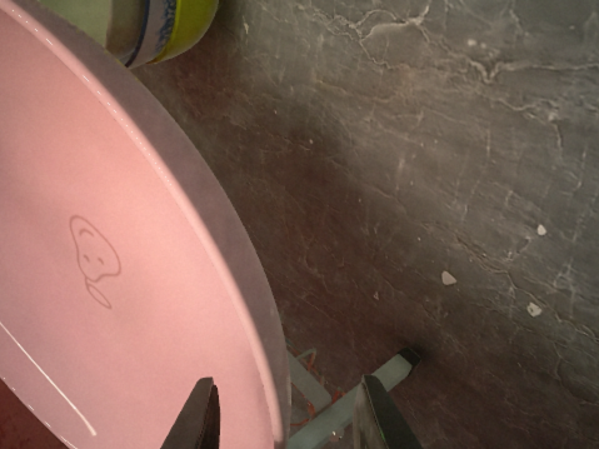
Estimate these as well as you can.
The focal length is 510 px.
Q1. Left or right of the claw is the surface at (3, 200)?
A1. Left.

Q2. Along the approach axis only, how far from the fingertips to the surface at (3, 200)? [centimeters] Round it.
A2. 9 cm.

